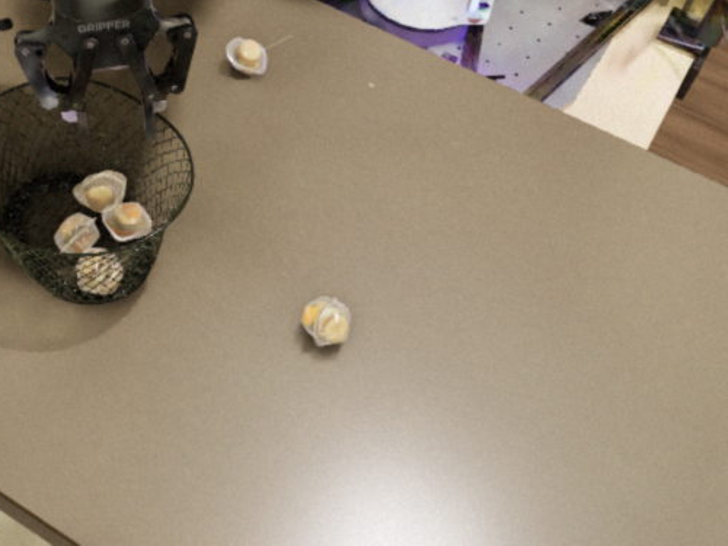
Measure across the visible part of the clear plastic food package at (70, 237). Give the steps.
Real size ≈ 3.7 cm
Edge pixels: (58, 246), (94, 222)
Size in pixels = sqrt((94 - 58)^2 + (246 - 222)^2) = 43 px
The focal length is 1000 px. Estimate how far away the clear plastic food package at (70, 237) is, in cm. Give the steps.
Distance = focal length * real size / size in pixels = 1000 * 3.7 / 43 = 86.0 cm
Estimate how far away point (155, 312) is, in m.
0.86
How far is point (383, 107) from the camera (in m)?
1.04
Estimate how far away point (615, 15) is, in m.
1.31
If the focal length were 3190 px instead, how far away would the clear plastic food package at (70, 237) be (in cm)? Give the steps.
Distance = focal length * real size / size in pixels = 3190 * 3.7 / 43 = 274.5 cm
